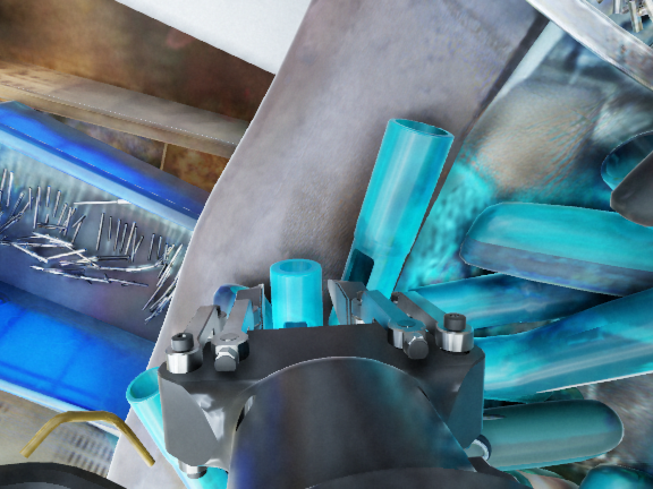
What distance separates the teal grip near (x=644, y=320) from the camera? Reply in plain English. About 18.1cm from the camera.
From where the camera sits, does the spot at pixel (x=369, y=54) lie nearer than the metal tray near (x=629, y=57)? Nope.
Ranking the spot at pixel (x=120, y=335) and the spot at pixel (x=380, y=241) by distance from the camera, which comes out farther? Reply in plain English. The spot at pixel (x=120, y=335), I'd say.
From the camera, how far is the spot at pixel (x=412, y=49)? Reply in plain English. About 19.9cm from the camera.
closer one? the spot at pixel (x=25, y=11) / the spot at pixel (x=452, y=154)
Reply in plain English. The spot at pixel (x=452, y=154) is nearer the lens.
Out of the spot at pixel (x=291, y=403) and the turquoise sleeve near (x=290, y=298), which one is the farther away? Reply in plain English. the turquoise sleeve near (x=290, y=298)
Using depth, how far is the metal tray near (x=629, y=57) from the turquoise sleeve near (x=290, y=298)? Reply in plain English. Close to 17.0cm.
